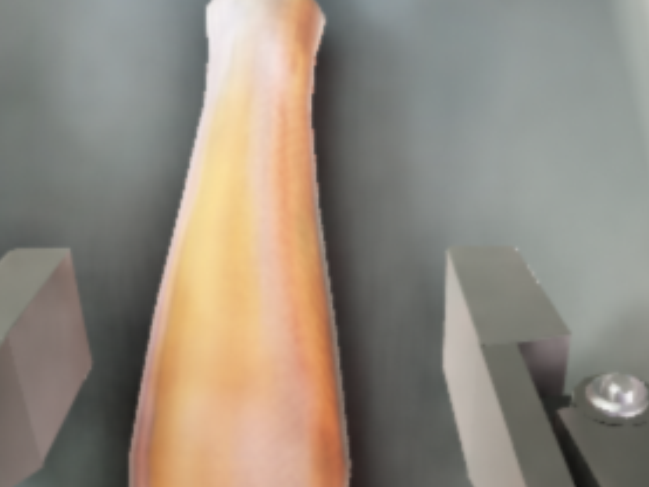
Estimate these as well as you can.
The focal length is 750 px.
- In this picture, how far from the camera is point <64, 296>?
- 0.076 m
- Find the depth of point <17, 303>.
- 0.067 m
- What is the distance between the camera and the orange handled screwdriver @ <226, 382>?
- 0.081 m
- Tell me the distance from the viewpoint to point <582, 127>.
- 0.106 m
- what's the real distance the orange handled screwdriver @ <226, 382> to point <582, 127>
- 0.063 m
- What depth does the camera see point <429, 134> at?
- 0.109 m
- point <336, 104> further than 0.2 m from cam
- no
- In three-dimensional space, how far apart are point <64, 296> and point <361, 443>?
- 0.044 m
